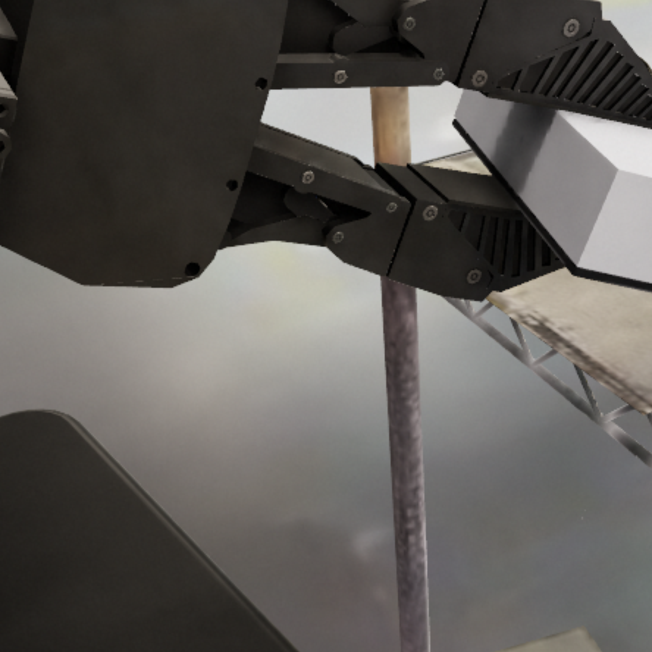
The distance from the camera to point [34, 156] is 23.6 cm.
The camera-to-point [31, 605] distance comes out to 97.9 cm.
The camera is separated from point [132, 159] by 24.5 cm.
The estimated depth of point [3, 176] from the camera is 23.6 cm.
